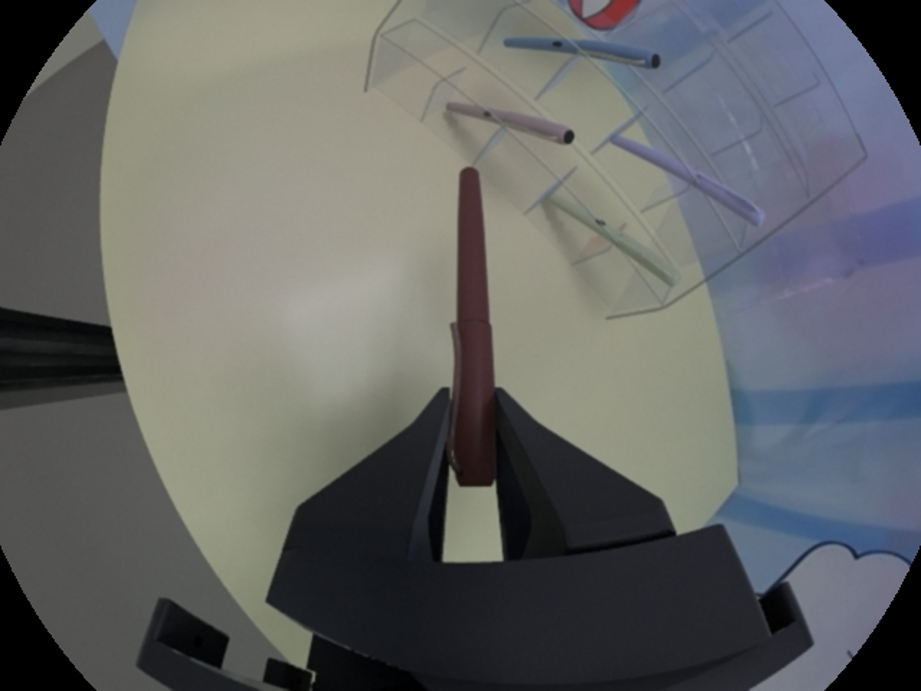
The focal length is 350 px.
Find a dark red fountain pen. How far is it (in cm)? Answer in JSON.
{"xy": [469, 421], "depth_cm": 10.5}
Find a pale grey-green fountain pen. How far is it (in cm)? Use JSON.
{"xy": [674, 279], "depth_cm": 20.2}
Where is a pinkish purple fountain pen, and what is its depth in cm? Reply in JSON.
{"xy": [564, 137], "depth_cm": 17.7}
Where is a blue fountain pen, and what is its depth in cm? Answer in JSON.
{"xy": [652, 59], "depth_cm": 12.7}
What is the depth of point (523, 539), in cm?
8.7
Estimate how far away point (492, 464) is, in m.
0.102
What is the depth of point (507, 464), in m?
0.102
